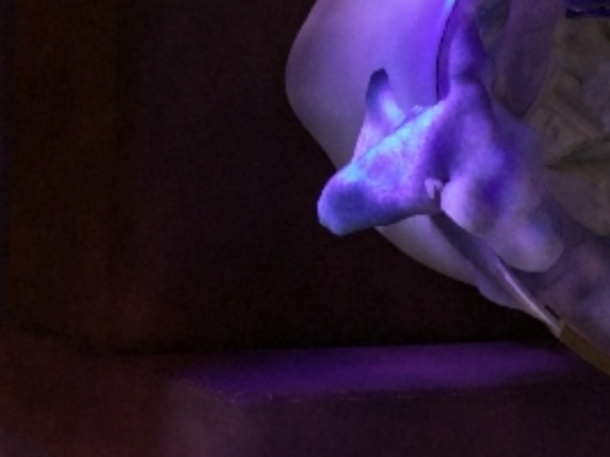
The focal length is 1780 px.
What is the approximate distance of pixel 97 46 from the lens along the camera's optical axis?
1.489m

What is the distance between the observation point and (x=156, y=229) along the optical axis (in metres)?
1.439

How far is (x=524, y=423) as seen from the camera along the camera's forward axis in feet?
4.267

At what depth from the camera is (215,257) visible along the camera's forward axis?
145.6 cm

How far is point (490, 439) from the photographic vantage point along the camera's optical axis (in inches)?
50.77

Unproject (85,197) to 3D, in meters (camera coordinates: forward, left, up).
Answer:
(1.503, 0.181, 0.026)

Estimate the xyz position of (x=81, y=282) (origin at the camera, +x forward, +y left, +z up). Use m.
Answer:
(1.507, 0.185, -0.044)

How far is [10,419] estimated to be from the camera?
1721 millimetres

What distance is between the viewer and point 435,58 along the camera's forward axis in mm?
1134

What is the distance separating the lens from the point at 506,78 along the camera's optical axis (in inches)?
49.52

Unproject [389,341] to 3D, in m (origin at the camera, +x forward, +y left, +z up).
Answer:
(1.535, -0.073, -0.097)

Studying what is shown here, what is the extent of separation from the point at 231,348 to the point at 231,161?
154 millimetres

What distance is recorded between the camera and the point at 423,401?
49.92 inches
